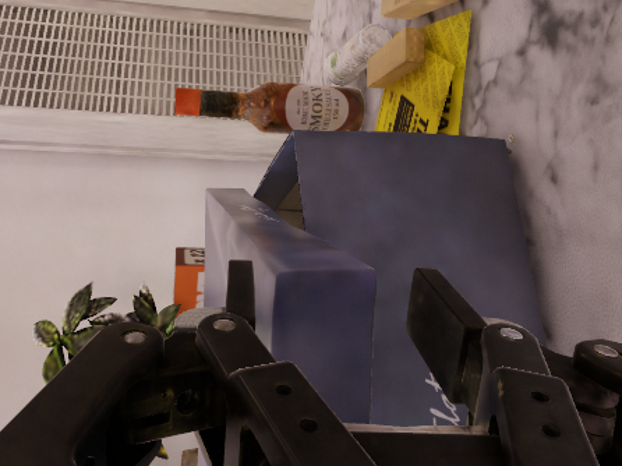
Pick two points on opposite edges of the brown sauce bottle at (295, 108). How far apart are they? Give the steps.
Actual span ~ 15.3 cm
Edges: (201, 102), (363, 114)
Span in the image = sqrt((363 - 201)**2 + (114 - 102)**2) = 162 px
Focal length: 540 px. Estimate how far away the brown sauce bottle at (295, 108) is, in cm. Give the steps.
Distance from the camera = focal length * actual span / span in the image = 540 * 15.3 / 162 = 51.0 cm
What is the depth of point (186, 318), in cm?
12.9
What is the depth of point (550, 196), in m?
0.27
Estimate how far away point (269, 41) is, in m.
1.59
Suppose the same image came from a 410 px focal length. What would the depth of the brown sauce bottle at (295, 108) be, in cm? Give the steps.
Distance from the camera = focal length * actual span / span in the image = 410 * 15.3 / 162 = 38.7 cm
